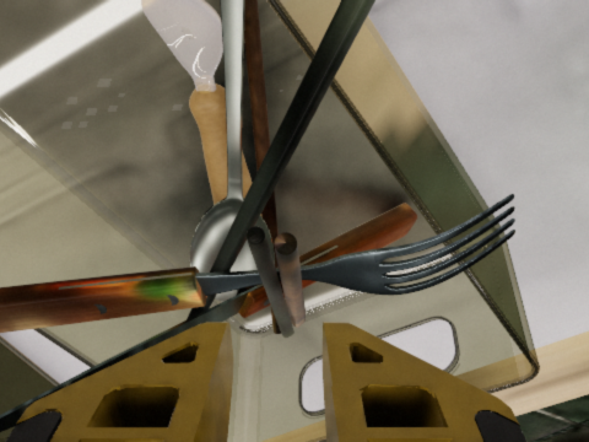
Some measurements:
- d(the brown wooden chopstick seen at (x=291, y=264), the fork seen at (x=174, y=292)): 4 inches
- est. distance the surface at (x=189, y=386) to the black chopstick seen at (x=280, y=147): 4 inches
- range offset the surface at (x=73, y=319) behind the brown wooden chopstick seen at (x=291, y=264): 4 inches
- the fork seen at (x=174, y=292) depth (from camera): 10 inches
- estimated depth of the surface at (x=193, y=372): 5 inches
